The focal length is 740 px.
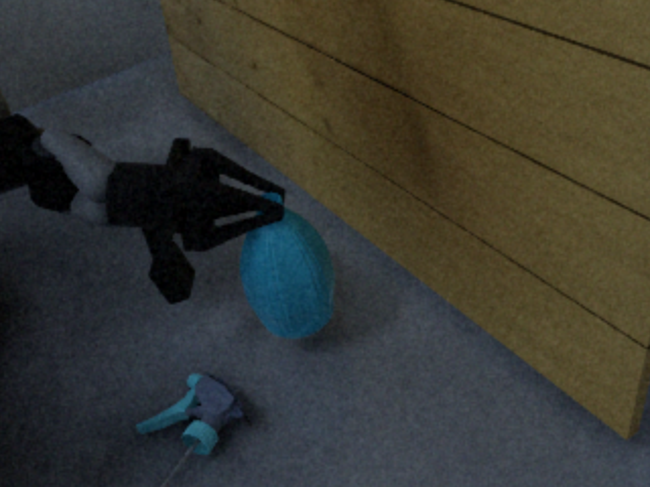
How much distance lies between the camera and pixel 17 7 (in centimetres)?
125.1

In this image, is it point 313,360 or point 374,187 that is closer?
point 313,360

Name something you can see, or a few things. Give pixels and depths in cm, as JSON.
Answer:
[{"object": "blue spray bottle", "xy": [283, 268], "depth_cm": 66.2}]

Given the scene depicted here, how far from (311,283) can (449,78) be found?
21.8 centimetres

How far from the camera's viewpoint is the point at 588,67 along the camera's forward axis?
1.552ft

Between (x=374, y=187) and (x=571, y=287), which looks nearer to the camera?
(x=571, y=287)

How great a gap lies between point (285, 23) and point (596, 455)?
0.539 metres

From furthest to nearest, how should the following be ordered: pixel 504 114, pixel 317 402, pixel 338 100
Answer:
1. pixel 338 100
2. pixel 317 402
3. pixel 504 114

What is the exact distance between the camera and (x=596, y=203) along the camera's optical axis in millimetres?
511

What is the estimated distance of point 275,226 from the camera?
65.7cm

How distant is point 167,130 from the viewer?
117.4cm

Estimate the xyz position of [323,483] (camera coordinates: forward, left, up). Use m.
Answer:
(0.617, 0.000, -0.199)

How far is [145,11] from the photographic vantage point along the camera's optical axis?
4.508 ft

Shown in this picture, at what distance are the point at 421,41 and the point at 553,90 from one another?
14.8 cm

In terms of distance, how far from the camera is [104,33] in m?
1.349

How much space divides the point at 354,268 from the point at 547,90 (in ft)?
1.207

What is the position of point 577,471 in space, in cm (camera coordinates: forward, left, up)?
(58.3, -20.3, -18.3)

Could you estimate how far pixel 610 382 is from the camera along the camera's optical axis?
0.568 m
